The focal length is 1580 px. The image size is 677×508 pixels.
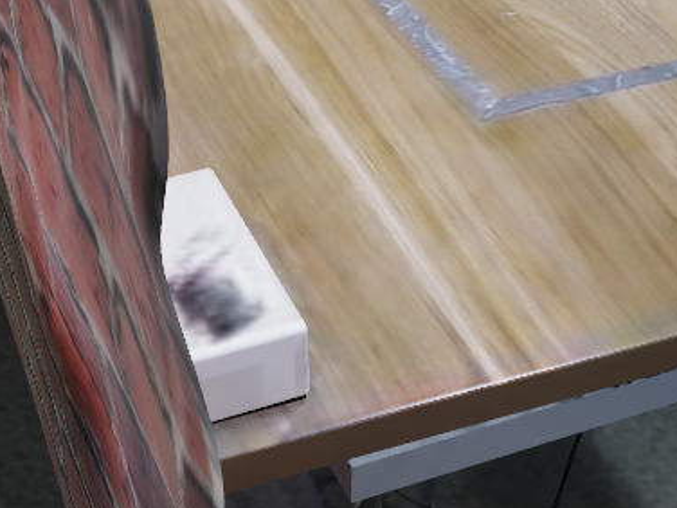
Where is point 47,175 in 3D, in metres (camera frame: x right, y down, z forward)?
(-0.129, -0.035, 0.695)

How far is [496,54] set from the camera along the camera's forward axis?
1005mm

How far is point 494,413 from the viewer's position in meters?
0.775

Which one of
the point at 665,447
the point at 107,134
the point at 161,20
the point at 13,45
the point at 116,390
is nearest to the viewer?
the point at 107,134

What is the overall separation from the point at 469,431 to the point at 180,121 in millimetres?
285

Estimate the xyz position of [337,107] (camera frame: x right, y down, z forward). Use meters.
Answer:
(-0.001, -0.089, 0.955)

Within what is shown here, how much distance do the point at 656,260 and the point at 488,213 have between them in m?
0.095

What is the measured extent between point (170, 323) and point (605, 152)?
519 millimetres

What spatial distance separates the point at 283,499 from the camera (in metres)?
1.875

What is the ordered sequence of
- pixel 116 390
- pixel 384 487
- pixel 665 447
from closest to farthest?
pixel 116 390, pixel 384 487, pixel 665 447

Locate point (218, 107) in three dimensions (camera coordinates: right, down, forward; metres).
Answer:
(-0.073, -0.089, 0.954)

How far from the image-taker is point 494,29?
1.030 metres

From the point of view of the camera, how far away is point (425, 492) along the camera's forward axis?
1.887 m

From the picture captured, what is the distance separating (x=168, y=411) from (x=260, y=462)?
0.213 m

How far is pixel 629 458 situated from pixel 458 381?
48.18 inches

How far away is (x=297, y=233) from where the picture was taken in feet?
2.809

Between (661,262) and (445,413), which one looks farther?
(661,262)

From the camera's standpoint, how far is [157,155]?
1.325ft

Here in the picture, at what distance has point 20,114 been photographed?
0.735 metres

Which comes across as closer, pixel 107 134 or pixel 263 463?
pixel 107 134

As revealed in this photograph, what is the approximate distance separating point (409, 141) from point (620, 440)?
1.119m

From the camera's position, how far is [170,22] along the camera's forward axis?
1034 millimetres

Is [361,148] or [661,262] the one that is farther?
[361,148]
